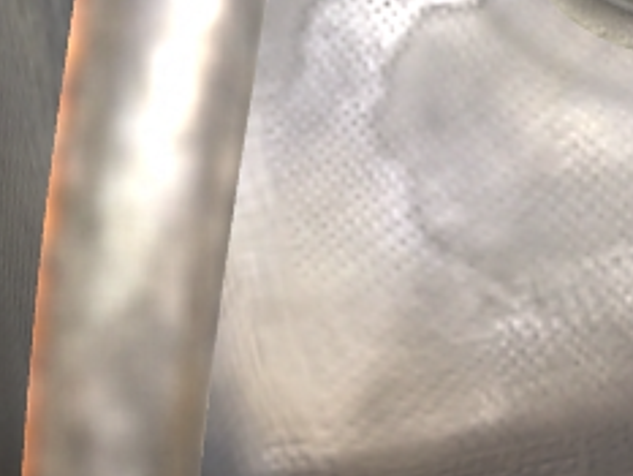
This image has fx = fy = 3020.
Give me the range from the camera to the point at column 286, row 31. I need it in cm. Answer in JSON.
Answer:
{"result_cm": 62}
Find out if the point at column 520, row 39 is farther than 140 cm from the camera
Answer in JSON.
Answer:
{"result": false}
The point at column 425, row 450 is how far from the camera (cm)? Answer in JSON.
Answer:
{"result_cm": 62}
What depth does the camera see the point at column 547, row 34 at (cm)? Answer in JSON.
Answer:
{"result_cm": 63}
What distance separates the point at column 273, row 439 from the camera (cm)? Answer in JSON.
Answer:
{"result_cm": 62}
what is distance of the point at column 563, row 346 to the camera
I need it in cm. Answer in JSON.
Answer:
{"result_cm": 62}
